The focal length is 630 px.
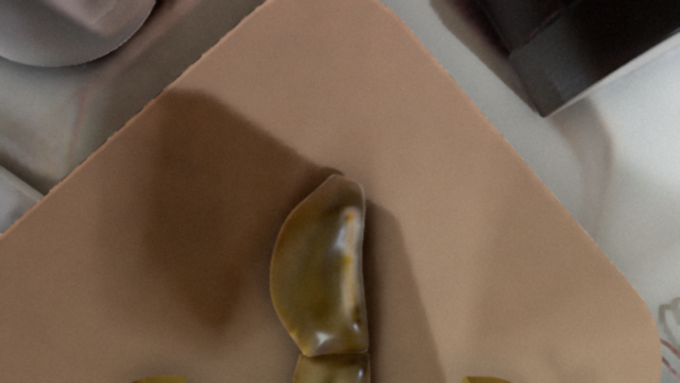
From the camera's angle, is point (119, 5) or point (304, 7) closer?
point (304, 7)

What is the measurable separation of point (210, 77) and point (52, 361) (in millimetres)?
53

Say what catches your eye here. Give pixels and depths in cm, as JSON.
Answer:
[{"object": "shiny gold ornament", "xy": [330, 344], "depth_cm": 9.8}]

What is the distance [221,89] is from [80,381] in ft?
0.174

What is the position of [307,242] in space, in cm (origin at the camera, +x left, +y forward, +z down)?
(0.5, 9.6, 0.8)

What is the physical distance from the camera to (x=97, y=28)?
12.9 centimetres

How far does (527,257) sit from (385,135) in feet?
0.102

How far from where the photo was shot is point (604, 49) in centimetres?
11.5

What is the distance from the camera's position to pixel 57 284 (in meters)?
0.103

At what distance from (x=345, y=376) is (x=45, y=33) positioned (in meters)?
0.085

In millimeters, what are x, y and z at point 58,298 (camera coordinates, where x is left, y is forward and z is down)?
(46, 103, 17)

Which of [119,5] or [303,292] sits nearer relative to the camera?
[303,292]

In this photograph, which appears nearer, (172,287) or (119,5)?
(172,287)

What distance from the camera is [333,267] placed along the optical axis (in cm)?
9.7

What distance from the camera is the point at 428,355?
0.342 feet

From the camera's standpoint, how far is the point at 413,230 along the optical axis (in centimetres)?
10.4

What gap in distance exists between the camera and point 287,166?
10.3 centimetres

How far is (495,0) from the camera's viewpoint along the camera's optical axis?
0.142 meters
